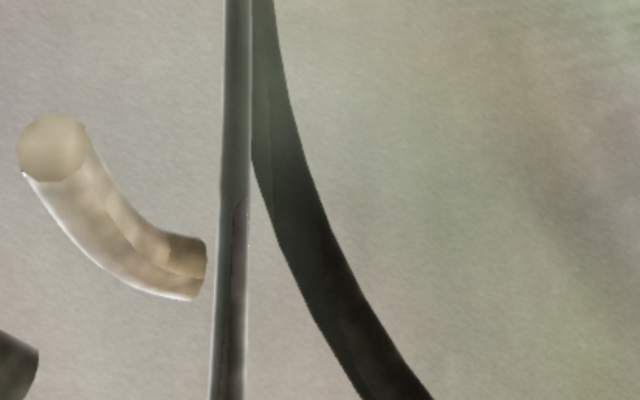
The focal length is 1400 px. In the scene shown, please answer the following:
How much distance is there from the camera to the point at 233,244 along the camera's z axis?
7.91 inches

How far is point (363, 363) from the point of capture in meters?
0.212

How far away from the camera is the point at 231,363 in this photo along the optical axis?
0.179 m

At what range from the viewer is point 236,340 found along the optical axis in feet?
0.604

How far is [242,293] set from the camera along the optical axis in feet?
0.636

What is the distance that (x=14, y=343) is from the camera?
2.36 inches

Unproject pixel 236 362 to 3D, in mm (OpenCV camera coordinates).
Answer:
(-11, 21, 180)

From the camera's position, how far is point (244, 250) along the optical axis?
202 mm

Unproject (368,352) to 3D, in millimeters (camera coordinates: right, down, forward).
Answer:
(7, 23, 212)

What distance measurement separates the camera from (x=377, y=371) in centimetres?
21.1

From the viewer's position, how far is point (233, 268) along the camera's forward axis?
19.6cm
